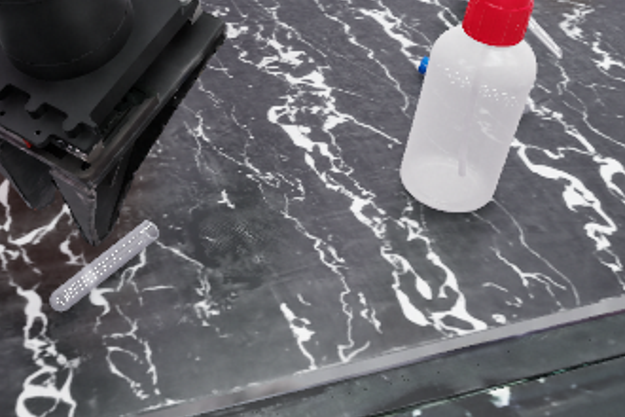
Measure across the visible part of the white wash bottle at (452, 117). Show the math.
Real size ~ 5.8 cm
Opposite edges: (417, 108), (515, 134)
Apparent size = sqrt((515 - 417)**2 + (134 - 108)**2) = 101 px
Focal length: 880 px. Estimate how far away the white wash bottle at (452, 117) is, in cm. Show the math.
Depth = focal length * real size / apparent size = 880 * 5.8 / 101 = 50.5 cm
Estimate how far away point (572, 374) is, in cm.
45.2
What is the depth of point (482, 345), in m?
0.472
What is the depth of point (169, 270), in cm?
48.5
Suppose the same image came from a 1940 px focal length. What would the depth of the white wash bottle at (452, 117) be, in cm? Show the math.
Depth = focal length * real size / apparent size = 1940 * 5.8 / 101 = 111.4 cm
